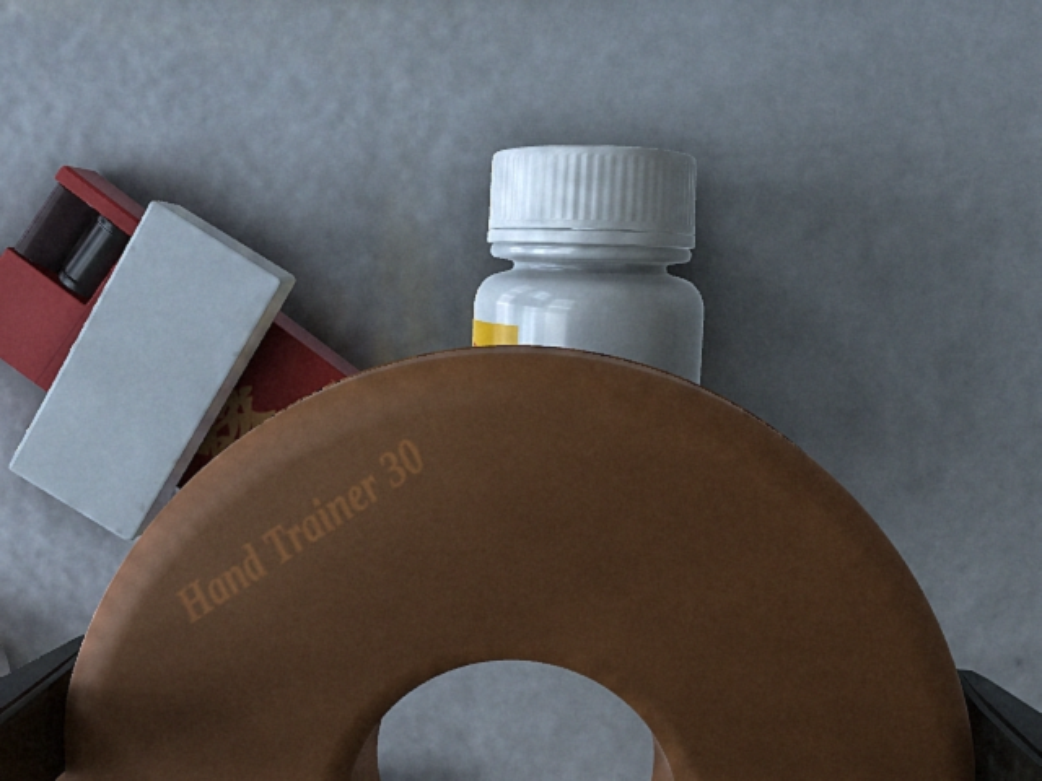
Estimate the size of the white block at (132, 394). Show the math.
True span ≈ 5.2 cm
Opposite edges: (68, 506), (227, 234)
Span in the image = √((227 - 68)² + (506 - 234)²) = 315 px
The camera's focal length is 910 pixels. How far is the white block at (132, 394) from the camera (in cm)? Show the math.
Depth = focal length · true span / span in the image = 910 · 5.2 / 315 = 15.0 cm
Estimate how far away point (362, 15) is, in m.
0.16
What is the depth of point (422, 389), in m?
0.08
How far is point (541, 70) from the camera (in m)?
0.16
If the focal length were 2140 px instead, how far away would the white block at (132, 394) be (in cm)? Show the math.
Depth = focal length · true span / span in the image = 2140 · 5.2 / 315 = 35.3 cm
